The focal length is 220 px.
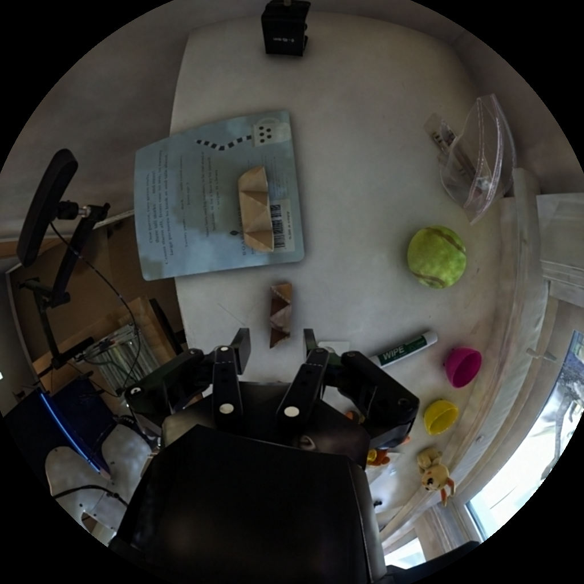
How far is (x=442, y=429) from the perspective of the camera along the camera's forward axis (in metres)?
0.240

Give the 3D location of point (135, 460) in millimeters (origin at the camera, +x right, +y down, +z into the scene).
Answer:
(-345, 371, 284)

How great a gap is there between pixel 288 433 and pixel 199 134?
0.256 metres

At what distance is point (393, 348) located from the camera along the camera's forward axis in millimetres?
233

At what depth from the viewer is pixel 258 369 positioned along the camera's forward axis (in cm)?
24.4

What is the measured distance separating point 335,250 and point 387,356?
0.135 metres

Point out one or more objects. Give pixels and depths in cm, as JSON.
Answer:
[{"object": "blue-grey rectangular slab", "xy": [211, 165], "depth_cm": 17.8}, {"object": "green tennis ball", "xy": [431, 263], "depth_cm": 16.3}, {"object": "yellow cup", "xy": [439, 412], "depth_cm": 23.0}, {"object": "clear plastic bag", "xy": [492, 154], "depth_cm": 9.7}, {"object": "magenta bowl", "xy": [465, 361], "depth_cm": 23.7}]

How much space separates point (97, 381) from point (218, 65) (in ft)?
3.147

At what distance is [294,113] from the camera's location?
0.179 metres

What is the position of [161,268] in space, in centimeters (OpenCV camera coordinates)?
(-13.9, -2.5, 20.3)

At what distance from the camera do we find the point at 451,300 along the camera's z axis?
226 mm

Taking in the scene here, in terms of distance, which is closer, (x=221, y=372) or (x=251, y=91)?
(x=221, y=372)

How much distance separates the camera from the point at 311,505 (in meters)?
0.028

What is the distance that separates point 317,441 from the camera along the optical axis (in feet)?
0.209

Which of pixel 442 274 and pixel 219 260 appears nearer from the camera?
pixel 442 274

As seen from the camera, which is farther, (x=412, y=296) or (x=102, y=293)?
(x=102, y=293)

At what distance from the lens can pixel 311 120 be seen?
181 mm

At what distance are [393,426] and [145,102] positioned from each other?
0.661 metres
